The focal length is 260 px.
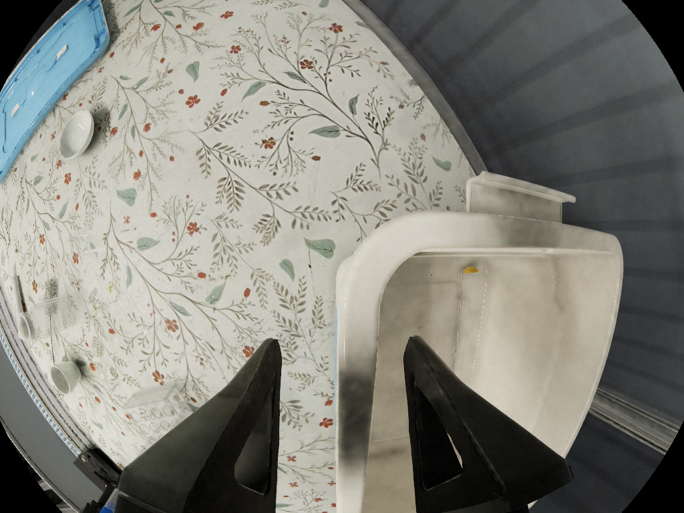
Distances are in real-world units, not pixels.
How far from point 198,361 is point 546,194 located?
1.116ft

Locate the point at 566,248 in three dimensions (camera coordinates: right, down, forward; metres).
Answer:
(0.122, -0.005, 0.105)

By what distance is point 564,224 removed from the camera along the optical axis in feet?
0.341

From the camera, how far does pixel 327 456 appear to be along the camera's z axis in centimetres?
27.5

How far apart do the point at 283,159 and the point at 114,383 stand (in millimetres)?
354

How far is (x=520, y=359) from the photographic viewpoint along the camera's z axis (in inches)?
8.87

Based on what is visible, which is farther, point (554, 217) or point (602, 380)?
point (602, 380)

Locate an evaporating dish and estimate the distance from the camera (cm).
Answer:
(83, 120), 17.9 cm

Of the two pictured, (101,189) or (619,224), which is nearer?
(619,224)

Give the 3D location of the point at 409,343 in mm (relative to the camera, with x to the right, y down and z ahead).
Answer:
(28, 35, 101)

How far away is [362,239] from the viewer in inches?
10.33

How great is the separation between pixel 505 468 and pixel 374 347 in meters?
0.059

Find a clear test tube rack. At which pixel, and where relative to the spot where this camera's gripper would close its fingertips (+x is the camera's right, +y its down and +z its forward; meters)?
(146, 403), offset (-0.212, 0.122, 0.094)

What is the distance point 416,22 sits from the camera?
0.223 meters

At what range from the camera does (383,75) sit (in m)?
0.253

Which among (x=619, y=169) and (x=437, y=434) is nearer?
(x=437, y=434)

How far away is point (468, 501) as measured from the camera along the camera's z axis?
38 mm

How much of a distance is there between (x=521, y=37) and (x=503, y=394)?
383mm

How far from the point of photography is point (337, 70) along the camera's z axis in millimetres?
244
